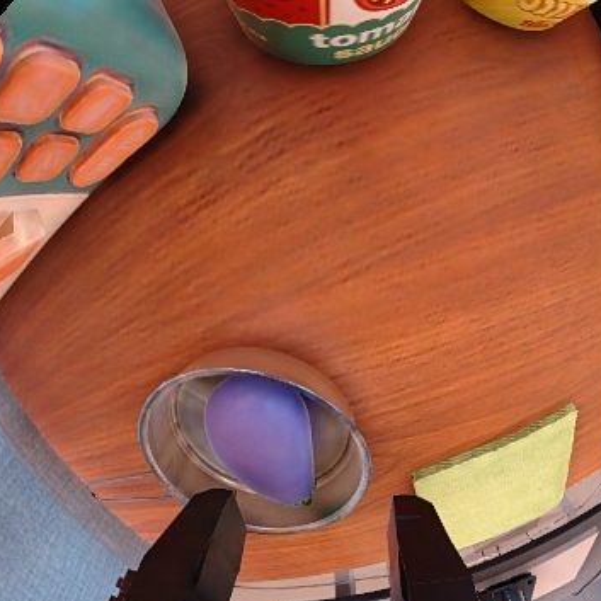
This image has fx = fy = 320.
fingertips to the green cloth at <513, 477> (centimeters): 13.4
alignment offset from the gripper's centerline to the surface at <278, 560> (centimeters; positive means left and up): 4.2, -15.2
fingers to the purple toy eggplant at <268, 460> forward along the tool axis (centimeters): 1.5
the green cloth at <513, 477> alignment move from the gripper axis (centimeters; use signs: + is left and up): -10.9, -5.6
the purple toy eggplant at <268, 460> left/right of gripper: left
